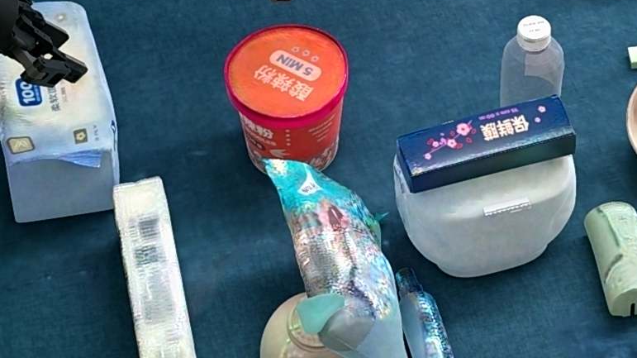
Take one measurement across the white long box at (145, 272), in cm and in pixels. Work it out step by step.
Actual span ≈ 5.0 cm
Edges: (125, 276), (179, 266)
Span in the image = √((179 - 125)² + (276 - 266)²) = 55 px
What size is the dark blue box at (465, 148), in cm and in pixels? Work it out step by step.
Actual span ≈ 16.4 cm
Edges: (399, 165), (569, 122)
Span in the image = √((569 - 399)² + (165 - 122)²) = 175 px
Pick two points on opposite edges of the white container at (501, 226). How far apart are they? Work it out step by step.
Actual span ≈ 16.1 cm
Edges: (400, 215), (569, 215)
Span in the image = 569 - 400 = 169 px
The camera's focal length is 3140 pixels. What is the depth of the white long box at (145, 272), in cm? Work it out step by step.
Depth = focal length · actual span / span in the image = 3140 · 5.0 / 55 = 285.5 cm
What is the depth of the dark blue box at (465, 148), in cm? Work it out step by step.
Depth = focal length · actual span / span in the image = 3140 · 16.4 / 175 = 294.3 cm
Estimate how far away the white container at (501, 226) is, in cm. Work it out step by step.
Depth = focal length · actual span / span in the image = 3140 · 16.1 / 169 = 299.1 cm
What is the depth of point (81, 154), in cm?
298.2
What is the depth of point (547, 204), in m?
2.943
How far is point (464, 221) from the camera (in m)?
2.922
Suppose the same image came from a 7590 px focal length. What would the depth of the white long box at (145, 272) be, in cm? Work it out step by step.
Depth = focal length · actual span / span in the image = 7590 · 5.0 / 55 = 690.0 cm
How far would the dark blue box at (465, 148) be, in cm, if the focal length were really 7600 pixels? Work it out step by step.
Depth = focal length · actual span / span in the image = 7600 · 16.4 / 175 = 712.2 cm
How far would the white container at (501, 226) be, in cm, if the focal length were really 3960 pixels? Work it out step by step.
Depth = focal length · actual span / span in the image = 3960 · 16.1 / 169 = 377.3 cm
